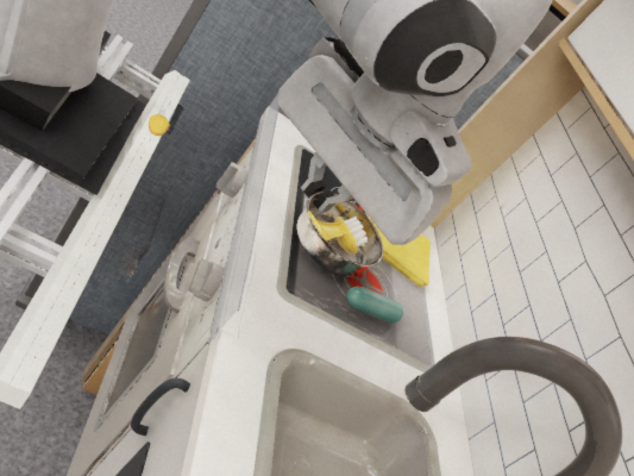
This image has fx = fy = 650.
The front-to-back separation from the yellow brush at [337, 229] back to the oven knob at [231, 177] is 14.0 cm.
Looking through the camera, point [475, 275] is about 76.1 cm away.
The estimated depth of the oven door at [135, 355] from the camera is 83.4 cm.
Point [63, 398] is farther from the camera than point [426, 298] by 35.4 cm.
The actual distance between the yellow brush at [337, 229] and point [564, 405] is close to 26.5 cm.
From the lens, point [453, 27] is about 44.4 cm away.
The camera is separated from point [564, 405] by 55.2 cm.
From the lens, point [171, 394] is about 59.6 cm away.
